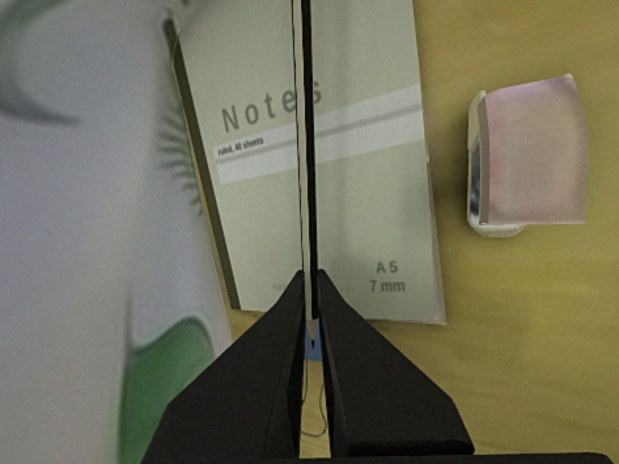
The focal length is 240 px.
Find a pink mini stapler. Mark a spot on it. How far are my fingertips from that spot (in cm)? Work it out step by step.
Where the fingertips would meet: pixel (311, 281), depth ~ 11.6 cm
Pink mini stapler: pixel (525, 176), depth ~ 7.4 cm
Ahead = object depth - fingertip depth = 7.4 - 11.6 = -4.2 cm
Right of the fingertips ~ 6.5 cm
Down from the fingertips ~ -4.0 cm
Total distance = sqrt(ahead**2 + right**2 + down**2) = sqrt((-4.2)**2 + 6.5**2 + (-4.0)**2) = 8.7 cm
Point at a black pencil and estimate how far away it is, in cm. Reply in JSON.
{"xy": [304, 119], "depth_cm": 9.5}
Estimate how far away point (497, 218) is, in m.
0.08
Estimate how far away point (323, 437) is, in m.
0.19
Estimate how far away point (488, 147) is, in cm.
7.9
